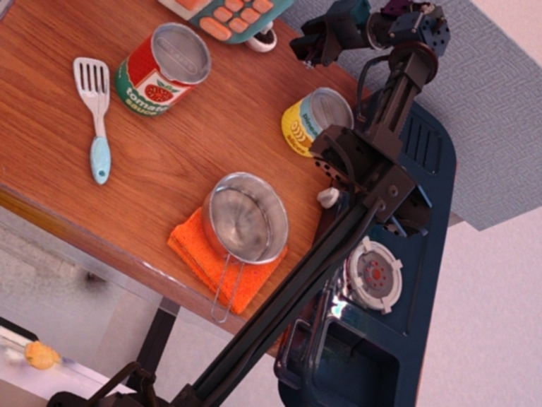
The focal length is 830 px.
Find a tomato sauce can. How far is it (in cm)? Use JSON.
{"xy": [139, 79], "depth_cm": 81.2}
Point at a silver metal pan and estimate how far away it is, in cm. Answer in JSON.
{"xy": [250, 237], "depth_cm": 88.0}
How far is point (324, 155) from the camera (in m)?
0.626
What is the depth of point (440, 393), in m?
2.046
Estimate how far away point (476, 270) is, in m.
2.301
